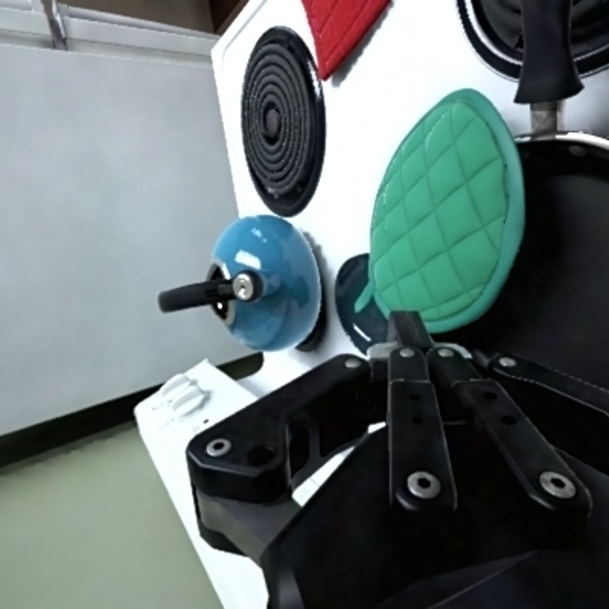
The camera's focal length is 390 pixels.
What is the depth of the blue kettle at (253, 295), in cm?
53.7
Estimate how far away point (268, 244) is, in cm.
49.0
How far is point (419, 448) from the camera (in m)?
0.08
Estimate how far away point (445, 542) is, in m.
0.07
